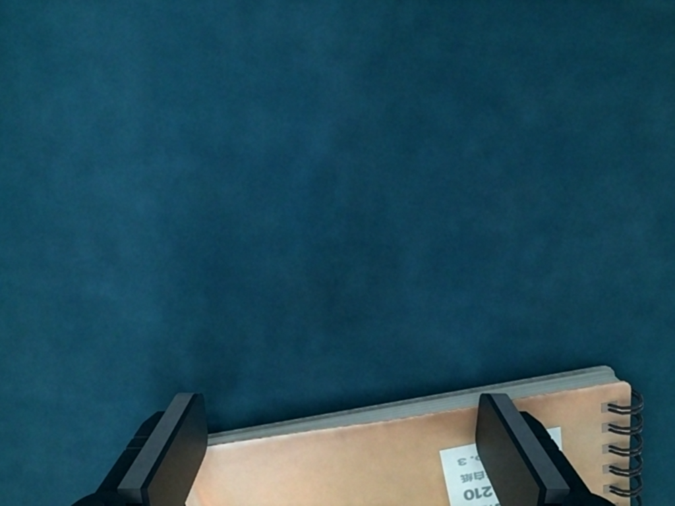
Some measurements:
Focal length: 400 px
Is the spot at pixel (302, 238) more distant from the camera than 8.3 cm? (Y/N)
Y

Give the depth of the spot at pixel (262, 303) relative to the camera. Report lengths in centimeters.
12.7

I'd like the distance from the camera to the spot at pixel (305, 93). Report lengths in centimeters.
10.9

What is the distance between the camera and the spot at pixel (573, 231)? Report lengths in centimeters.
11.9

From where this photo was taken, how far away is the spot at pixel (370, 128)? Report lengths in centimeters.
11.1

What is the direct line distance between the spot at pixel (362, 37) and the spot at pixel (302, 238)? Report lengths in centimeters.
5.7

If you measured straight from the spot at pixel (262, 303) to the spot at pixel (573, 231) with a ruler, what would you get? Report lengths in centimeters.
9.7

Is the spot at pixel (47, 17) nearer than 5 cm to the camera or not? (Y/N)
N

